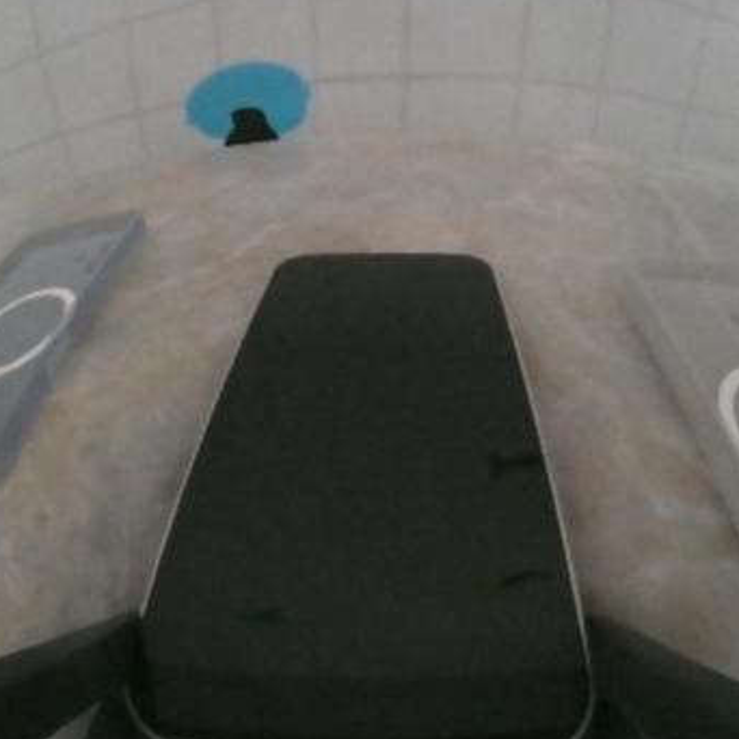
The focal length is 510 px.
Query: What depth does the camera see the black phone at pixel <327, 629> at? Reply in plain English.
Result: Somewhere near 2.7 inches.
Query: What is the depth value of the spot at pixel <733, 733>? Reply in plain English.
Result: Close to 1.1 inches.
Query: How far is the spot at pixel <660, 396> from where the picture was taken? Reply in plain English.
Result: 4.8 inches or so.
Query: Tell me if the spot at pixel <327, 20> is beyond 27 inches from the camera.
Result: No.
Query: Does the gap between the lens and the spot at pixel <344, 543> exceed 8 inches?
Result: No.
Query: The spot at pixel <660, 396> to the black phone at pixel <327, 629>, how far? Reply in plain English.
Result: They're about 4.2 inches apart.
